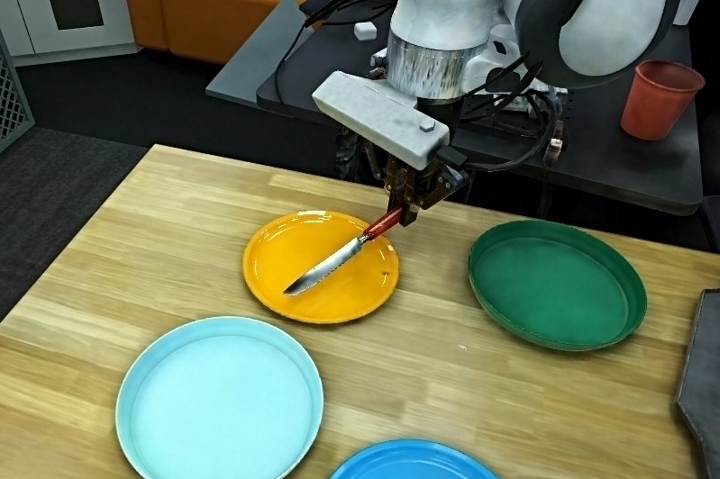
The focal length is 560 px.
Q1. Which is nearest the camera out of the knife at (x=328, y=265) and the light turquoise plate at (x=198, y=438)?
A1. the light turquoise plate

Q2. From the camera, how far is the green plate at (x=566, y=271) in m?
A2. 0.648 m

Q3. Whats the length of the red cup at (x=647, y=117)
In m, please.
A3. 0.103 m

Q4. So how far away from us is the red cup at (x=647, y=117) in this picture in m?
A4. 0.731 m

